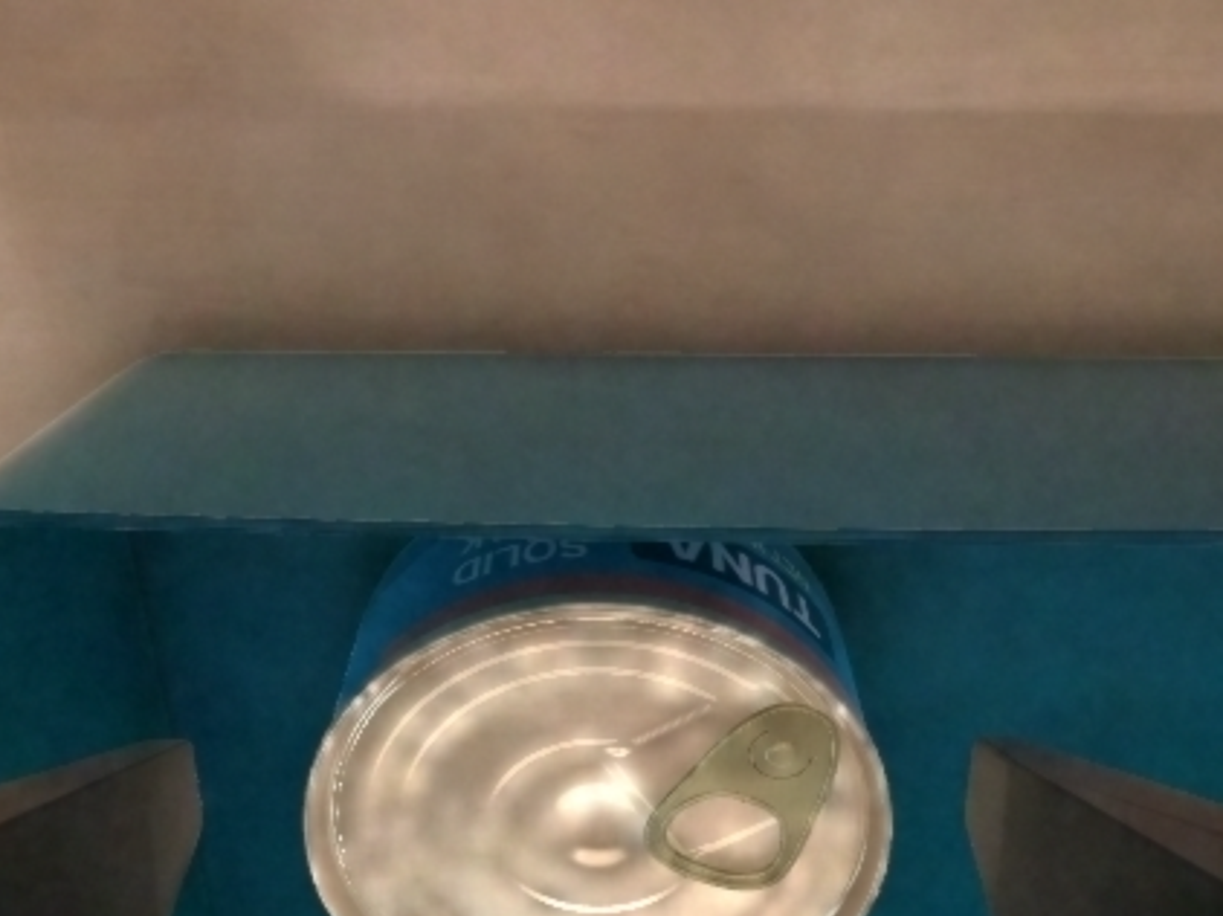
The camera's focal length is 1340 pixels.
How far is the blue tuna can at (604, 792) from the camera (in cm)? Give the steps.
Actual size ≈ 8.5 cm
Edges: (307, 787), (889, 797)
Size in pixels = √((889 - 307)² + (797 - 787)²) = 582 px
Distance = focal length × actual size / size in pixels = 1340 × 8.5 / 582 = 19.6 cm
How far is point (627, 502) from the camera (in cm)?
15.2
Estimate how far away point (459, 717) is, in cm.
19.0
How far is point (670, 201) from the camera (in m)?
0.19
